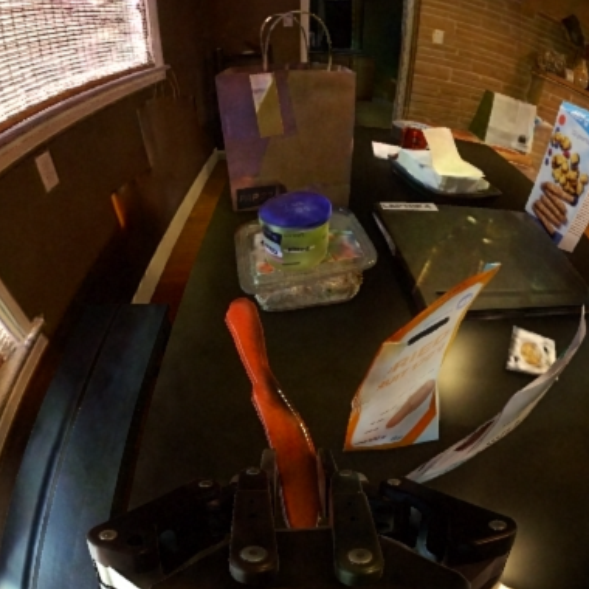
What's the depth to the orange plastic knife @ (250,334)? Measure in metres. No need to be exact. 0.22
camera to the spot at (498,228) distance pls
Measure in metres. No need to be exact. 0.57
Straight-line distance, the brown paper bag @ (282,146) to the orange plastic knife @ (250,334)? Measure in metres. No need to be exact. 0.42
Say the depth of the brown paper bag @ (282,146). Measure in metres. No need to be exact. 0.53
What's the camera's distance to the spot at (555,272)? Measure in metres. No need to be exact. 0.48
